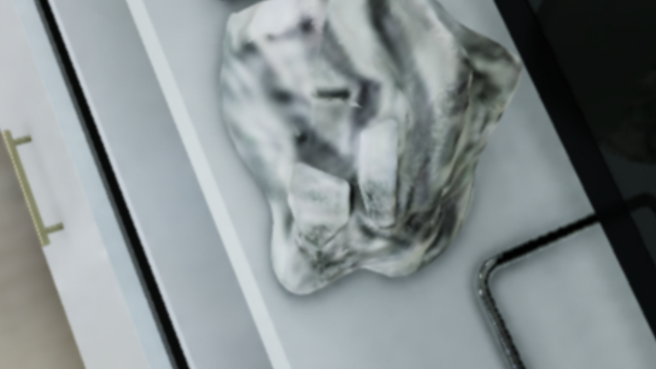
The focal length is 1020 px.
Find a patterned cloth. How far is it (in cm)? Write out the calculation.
Location: (341, 60)
Endpoints: (245, 162), (520, 70)
Apparent span = √((520 − 245)² + (162 − 70)²) = 290 px
Actual span ≈ 19.5 cm
Depth = focal length × actual span ÷ apparent span = 1020 × 19.5 ÷ 290 = 68.6 cm
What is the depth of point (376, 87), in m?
0.632
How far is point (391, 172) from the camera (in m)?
0.630
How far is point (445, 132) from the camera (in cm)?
64.3
